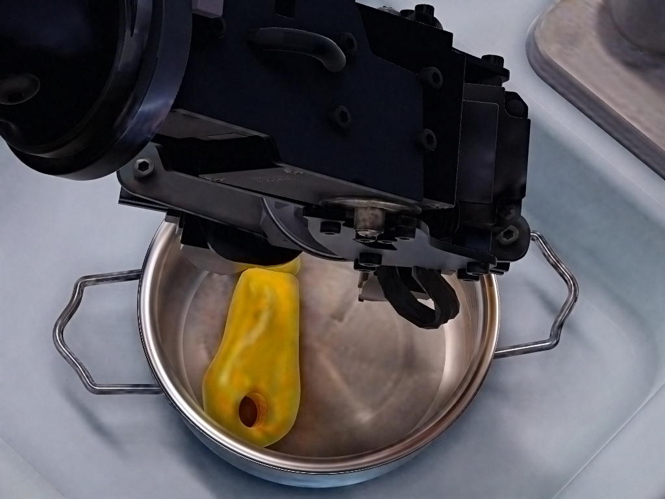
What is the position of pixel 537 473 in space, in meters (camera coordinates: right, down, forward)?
(0.058, 0.064, 0.690)

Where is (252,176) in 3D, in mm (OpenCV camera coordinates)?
(-15, -14, 468)

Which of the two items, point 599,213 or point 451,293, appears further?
point 599,213

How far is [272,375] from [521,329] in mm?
80

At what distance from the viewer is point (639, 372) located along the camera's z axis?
70.4 cm

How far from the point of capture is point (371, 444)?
2.266 feet

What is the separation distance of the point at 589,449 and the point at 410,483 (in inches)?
2.04

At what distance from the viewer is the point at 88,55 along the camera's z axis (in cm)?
41.7

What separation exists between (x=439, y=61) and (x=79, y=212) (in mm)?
256

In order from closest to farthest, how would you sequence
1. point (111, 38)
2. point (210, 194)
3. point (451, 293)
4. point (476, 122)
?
point (111, 38), point (476, 122), point (451, 293), point (210, 194)

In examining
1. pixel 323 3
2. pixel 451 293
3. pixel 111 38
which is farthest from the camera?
pixel 451 293

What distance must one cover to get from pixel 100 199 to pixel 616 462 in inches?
7.13

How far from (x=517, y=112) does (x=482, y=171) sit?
0.017 m

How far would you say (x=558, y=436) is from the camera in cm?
69.6

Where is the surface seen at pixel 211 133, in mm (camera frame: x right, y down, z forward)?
(-23, -22, 459)

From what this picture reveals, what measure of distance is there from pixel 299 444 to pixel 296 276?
0.052 m

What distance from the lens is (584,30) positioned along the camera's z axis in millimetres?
680

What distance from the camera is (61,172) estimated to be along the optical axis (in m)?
0.431

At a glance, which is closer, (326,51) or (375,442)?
(326,51)

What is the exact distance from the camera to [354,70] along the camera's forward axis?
1.513ft

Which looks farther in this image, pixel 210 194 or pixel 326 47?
pixel 210 194

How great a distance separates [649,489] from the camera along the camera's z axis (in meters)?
0.630

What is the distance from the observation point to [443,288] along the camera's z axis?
0.552m
